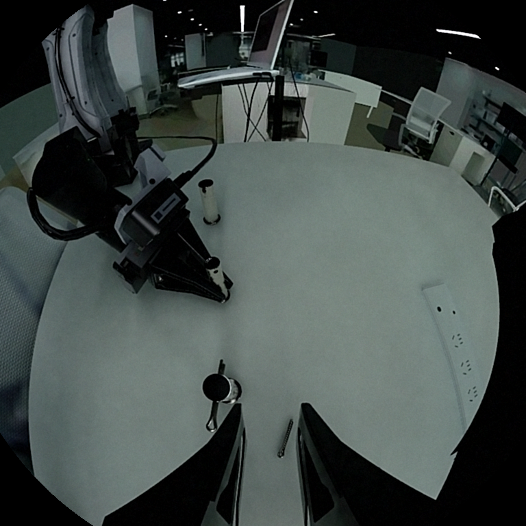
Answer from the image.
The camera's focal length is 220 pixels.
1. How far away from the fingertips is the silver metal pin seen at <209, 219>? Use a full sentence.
The distance from the fingertips to the silver metal pin seen at <209, 219> is 10.2 inches.
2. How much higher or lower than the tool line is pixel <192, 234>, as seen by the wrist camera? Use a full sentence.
The up/down move of the end effector in its own frame that lines it up with pixel <192, 234> is 2.9 inches up.
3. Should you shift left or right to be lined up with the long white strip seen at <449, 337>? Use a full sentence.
To line up with the long white strip seen at <449, 337>, the gripper must shift right.
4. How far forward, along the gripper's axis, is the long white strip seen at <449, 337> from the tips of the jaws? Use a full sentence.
For the fingertips to be even with the long white strip seen at <449, 337>, the arm must advance 4.1 inches.
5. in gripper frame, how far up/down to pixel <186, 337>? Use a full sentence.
The TCP, moving up or down in the end effector's frame to center on pixel <186, 337>, needs to go 1.2 inches down.
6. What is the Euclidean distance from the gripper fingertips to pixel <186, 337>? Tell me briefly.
Straight-line range from the fingertips to pixel <186, 337>: 5.7 inches.
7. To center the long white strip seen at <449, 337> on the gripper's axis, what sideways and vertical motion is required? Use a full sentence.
To line the gripper up with the long white strip seen at <449, 337> in its own frame, it should move 9.6 inches right and 1.9 inches down.
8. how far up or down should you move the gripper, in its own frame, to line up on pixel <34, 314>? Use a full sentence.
In the gripper's frame, the vertical correction needed to align with pixel <34, 314> is 1.7 inches down.
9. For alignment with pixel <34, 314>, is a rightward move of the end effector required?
No.
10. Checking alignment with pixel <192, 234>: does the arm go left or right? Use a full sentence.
In the photo, pixel <192, 234> is found to the left of the gripper.
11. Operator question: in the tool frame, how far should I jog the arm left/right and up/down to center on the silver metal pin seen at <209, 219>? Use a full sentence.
Aligning the claw with the silver metal pin seen at <209, 219> in the gripper frame takes 3.1 inches left and 3.4 inches up.
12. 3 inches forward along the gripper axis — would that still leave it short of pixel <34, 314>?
Yes.
